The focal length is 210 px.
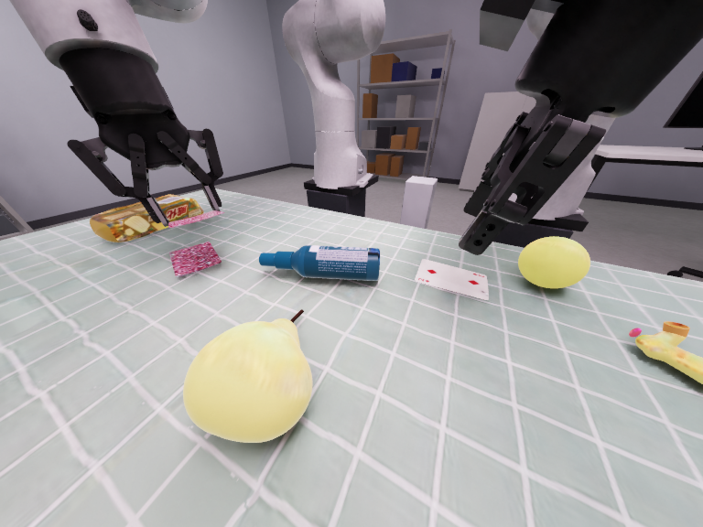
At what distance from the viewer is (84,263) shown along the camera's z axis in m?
0.312

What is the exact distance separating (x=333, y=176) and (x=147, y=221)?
42.0cm

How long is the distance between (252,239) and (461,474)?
0.389 meters

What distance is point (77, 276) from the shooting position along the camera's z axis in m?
0.284

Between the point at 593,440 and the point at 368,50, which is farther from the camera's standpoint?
the point at 368,50

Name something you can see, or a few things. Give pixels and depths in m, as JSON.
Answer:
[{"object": "yellow rubber chicken", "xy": [664, 347], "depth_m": 0.173}, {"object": "flat rectangle", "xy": [440, 277], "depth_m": 0.276}, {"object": "yellow pear", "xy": [250, 398], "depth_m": 0.106}, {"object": "yellow ball", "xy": [562, 255], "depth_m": 0.226}, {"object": "blue bottle", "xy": [316, 257], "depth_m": 0.252}, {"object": "pink patterned rectangle", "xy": [195, 255], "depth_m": 0.323}]

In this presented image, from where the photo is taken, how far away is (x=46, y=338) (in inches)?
8.03

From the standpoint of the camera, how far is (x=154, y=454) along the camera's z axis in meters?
0.133

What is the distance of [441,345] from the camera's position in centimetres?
19.7

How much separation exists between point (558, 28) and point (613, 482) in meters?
0.273

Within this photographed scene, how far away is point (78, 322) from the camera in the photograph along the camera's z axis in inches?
8.65

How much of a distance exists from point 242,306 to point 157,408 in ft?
0.340

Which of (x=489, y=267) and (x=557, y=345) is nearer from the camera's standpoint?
(x=557, y=345)

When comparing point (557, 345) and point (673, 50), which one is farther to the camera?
point (557, 345)

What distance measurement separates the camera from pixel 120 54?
206 millimetres

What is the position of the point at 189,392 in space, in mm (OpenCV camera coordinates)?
(-87, 69, 111)

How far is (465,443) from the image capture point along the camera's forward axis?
0.137 m

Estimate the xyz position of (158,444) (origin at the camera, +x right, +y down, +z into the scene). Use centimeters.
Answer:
(-12.7, 11.9, 13.7)
